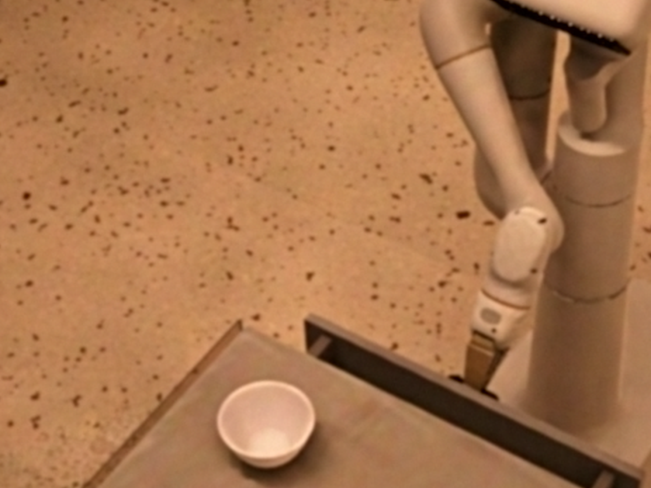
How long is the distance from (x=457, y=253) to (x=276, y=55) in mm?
881

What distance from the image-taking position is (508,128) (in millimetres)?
2143

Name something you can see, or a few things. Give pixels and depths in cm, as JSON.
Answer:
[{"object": "white bowl", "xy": [262, 424], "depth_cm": 200.2}]

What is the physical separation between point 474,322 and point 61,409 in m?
1.219

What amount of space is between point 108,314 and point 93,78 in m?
0.863

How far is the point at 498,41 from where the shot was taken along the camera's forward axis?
2268 millimetres

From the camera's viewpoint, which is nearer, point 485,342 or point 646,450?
point 485,342

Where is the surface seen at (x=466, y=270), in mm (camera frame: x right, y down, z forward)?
(323, 61, 3328)

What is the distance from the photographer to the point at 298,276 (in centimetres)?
332.9

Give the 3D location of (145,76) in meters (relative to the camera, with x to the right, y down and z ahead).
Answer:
(-0.478, -0.444, 3.867)

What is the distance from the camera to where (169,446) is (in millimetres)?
1993

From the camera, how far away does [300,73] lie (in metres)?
3.858

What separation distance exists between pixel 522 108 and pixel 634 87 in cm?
19.3

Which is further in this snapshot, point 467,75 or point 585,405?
point 585,405

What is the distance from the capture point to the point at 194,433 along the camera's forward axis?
200.8cm

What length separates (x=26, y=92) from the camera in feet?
12.578

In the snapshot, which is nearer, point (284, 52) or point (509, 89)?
point (509, 89)

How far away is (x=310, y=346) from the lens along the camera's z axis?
7.673ft
